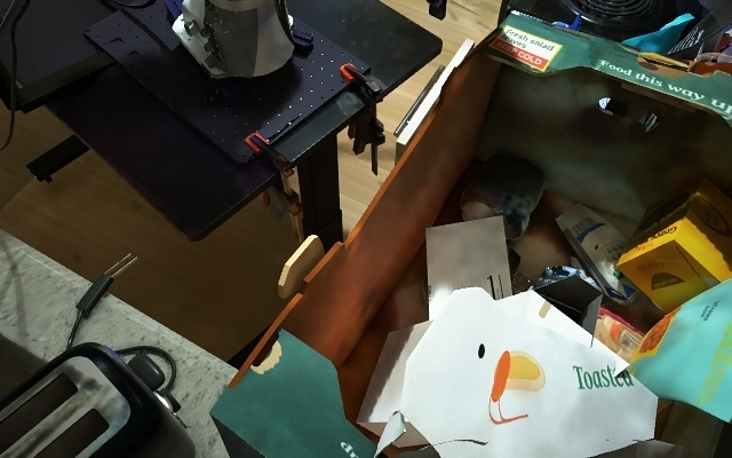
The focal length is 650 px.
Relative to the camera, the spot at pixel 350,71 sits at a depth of 111.9 centimetres.
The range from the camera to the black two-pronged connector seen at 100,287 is 90.6 centimetres.
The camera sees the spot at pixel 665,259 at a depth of 79.6 centimetres.
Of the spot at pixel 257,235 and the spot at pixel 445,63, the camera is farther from the spot at pixel 445,63.
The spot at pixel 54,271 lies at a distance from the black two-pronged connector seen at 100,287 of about 8.7 centimetres.
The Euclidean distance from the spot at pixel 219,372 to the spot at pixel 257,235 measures 115.7 centimetres.
